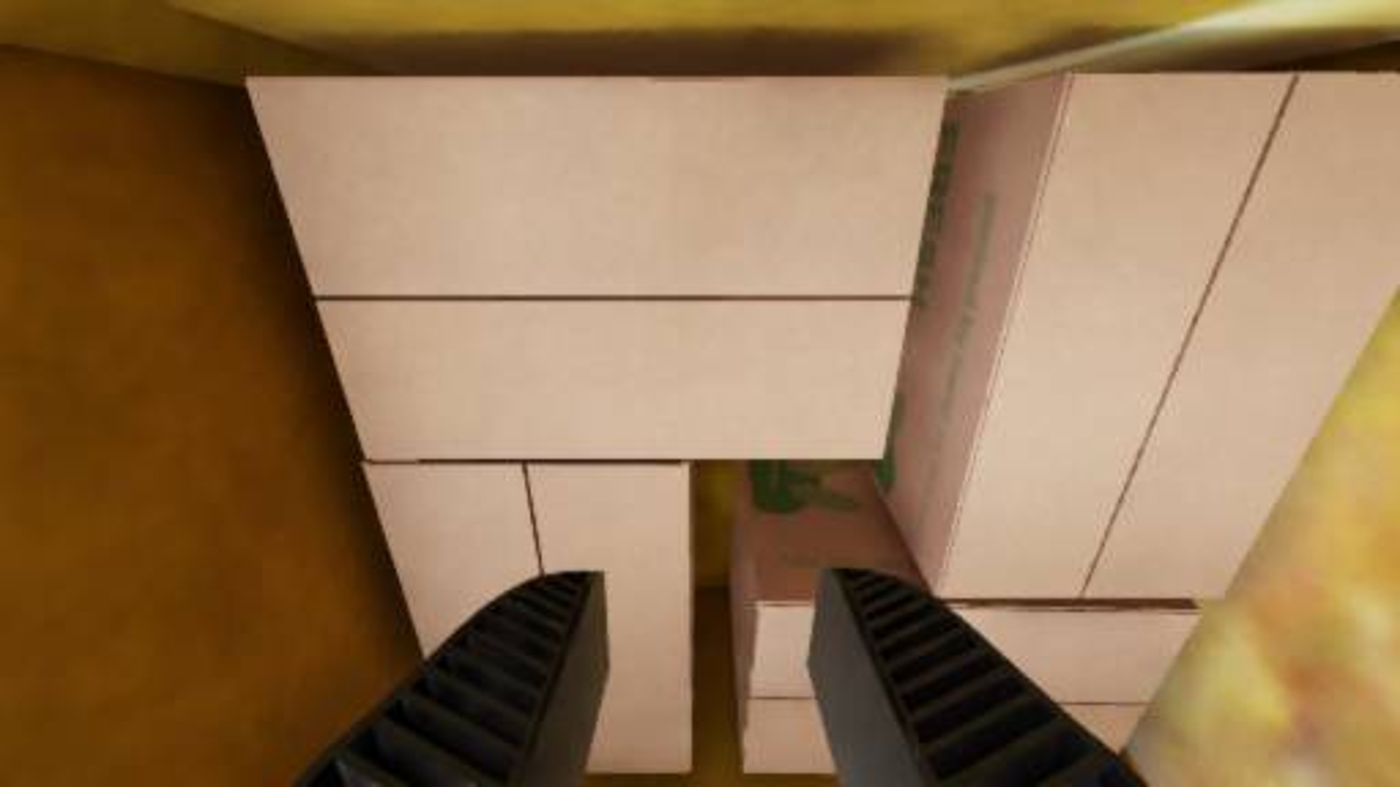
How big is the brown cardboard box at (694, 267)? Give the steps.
Physical span ≈ 17.5 cm
Opposite edges: (304, 267), (916, 267)
Span in the image = 916 − 304 = 612 px
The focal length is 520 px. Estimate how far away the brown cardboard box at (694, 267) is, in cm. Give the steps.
Distance from the camera = focal length × physical span / span in the image = 520 × 17.5 / 612 = 14.9 cm
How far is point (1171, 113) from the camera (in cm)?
13.1
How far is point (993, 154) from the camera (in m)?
0.16
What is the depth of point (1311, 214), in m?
0.14
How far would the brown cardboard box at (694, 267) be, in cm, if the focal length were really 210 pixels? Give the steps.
Distance from the camera = focal length × physical span / span in the image = 210 × 17.5 / 612 = 6.0 cm
